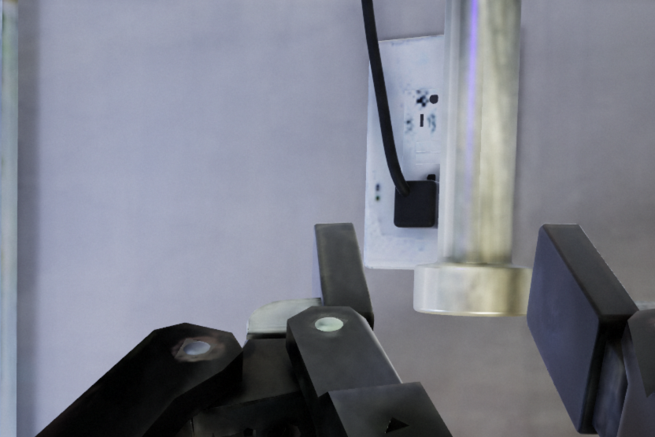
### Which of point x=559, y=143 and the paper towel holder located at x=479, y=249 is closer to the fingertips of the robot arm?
the paper towel holder located at x=479, y=249

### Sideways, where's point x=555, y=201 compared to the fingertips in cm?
10.5 cm right

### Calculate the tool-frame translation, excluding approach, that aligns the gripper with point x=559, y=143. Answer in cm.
10.6 cm right, 6.7 cm down

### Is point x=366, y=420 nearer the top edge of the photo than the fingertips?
no

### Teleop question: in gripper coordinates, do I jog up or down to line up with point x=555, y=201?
down

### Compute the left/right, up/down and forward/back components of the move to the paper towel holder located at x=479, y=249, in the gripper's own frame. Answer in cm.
2.6 cm right, 3.4 cm down, 8.1 cm forward

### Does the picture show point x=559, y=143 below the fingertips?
no

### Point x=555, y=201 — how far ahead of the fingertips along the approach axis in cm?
approx. 26.5 cm

